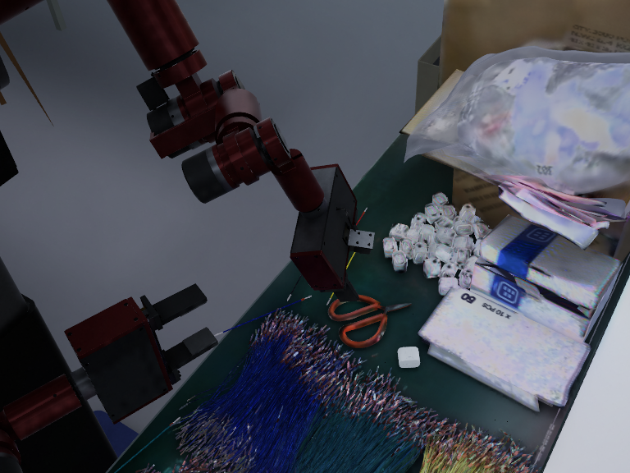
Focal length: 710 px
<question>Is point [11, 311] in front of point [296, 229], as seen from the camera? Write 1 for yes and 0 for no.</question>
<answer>0</answer>
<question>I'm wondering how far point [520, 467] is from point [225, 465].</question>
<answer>about 37.3 centimeters</answer>
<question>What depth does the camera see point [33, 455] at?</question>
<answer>about 125.2 centimeters</answer>
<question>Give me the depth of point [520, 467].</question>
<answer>about 88.9 centimeters</answer>
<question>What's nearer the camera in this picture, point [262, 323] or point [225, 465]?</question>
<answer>point [225, 465]</answer>
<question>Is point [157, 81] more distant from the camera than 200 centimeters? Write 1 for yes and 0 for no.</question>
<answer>0</answer>
